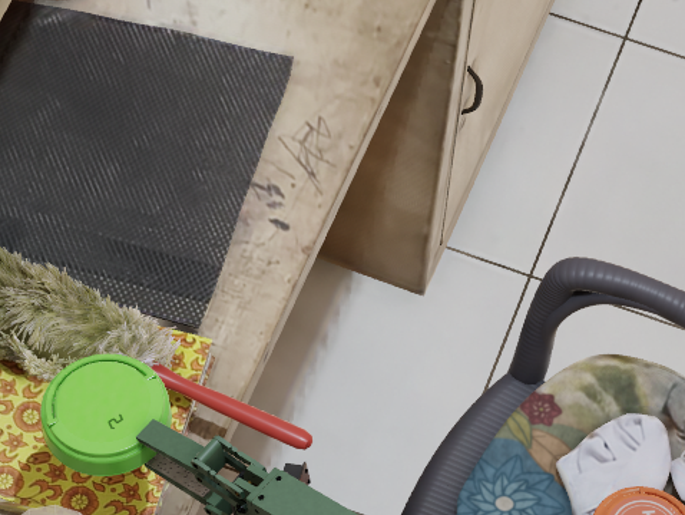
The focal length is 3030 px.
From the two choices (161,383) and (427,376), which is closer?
(161,383)

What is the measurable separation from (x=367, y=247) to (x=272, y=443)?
0.924ft

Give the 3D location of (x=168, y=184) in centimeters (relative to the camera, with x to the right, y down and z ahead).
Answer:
(-17.1, -7.2, 297.0)

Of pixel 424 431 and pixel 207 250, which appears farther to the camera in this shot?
pixel 424 431

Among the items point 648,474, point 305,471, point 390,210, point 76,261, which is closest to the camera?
point 305,471

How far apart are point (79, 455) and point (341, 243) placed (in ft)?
4.18

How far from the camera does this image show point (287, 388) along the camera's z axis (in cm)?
379.4

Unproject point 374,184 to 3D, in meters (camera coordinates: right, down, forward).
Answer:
(0.039, -0.089, 3.706)

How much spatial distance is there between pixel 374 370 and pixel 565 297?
68.8 centimetres

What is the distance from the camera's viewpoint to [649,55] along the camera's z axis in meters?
4.09

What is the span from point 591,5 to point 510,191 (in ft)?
1.07

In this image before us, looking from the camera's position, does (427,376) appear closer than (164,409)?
No

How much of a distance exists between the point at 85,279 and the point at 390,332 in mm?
988

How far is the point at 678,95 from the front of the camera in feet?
13.32

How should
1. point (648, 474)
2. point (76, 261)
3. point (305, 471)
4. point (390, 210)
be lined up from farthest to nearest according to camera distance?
point (390, 210)
point (648, 474)
point (76, 261)
point (305, 471)

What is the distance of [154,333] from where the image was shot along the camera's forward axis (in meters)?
2.78

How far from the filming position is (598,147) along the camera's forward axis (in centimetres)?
400.9

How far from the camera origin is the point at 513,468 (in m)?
3.19

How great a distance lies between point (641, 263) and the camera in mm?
3918

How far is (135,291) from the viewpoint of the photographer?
2904 millimetres

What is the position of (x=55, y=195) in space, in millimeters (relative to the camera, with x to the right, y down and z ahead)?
(-281, -60, 2956)

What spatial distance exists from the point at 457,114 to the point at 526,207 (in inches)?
15.12

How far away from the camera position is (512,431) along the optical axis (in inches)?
126.07
